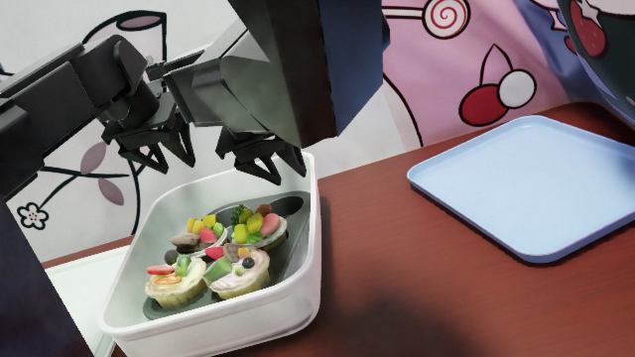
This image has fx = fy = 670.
Give the depth of the fruit tart cupcake at (x=166, y=282) relative to the camera.
Answer: 77.4 cm
Please report the distance between the lens and the blue tray at (x=545, y=184).
Answer: 81.6 cm
Let me know the depth of the pink strawberry cupcake at (x=243, y=271).
Answer: 74.4 cm
How far is the blue tray at (x=545, y=184) away from the pink strawberry cupcake at (x=243, y=271)?
Answer: 37.7 cm
Does pixel (x=126, y=57) or pixel (x=195, y=96) sit farther from the camera?
Answer: Pixel (x=126, y=57)
Checking: how far is pixel (x=597, y=122) from my camera right now?
Answer: 92.5 cm
